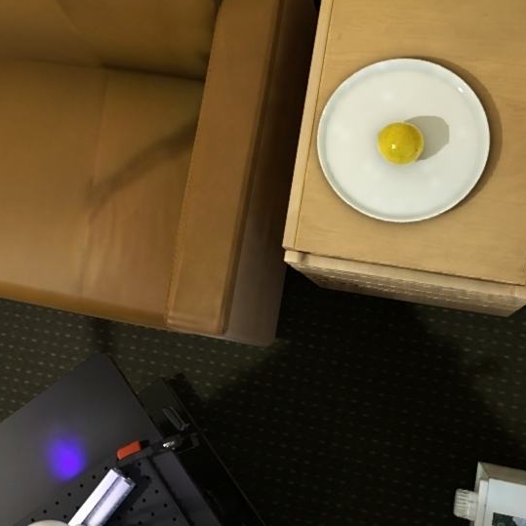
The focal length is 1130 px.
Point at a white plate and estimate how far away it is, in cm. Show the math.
Pixel: (452, 145)
Opposite edges: (317, 140), (489, 140)
Size in the image = 489 − 317 = 172 px
Physical size ≈ 26.7 cm
Distance = focal length × physical size / size in the image = 1130 × 26.7 / 172 = 175.4 cm
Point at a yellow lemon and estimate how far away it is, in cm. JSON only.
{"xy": [397, 146], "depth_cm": 174.0}
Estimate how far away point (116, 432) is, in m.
1.860
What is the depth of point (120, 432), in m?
1.858
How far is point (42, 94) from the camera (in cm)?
230.7
